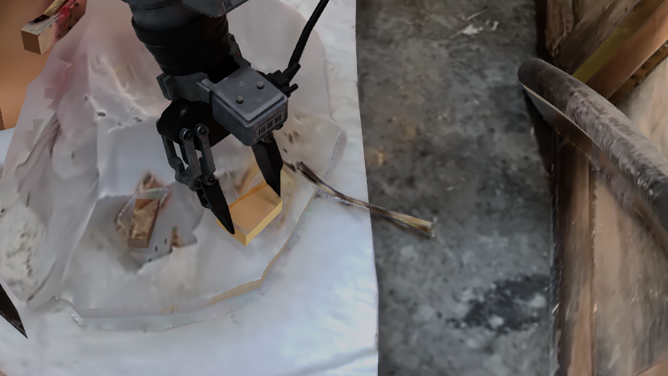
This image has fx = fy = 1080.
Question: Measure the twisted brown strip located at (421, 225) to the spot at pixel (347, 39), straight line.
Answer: 0.234 m

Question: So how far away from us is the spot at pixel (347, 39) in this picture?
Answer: 1.108 m

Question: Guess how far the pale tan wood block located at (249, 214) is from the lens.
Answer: 0.890 m

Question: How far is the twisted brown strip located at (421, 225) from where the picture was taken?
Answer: 0.982 m

